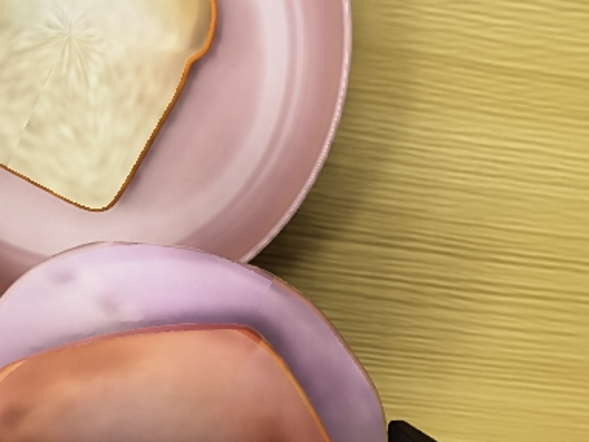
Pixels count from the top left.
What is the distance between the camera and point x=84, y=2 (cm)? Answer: 18.8 cm
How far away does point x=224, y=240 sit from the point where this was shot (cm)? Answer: 22.6 cm
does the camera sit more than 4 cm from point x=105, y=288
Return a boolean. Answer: True
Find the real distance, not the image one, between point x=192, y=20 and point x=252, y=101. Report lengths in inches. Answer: 1.6 in
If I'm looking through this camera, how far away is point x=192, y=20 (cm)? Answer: 19.6 cm
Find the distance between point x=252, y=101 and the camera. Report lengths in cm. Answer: 22.3 cm
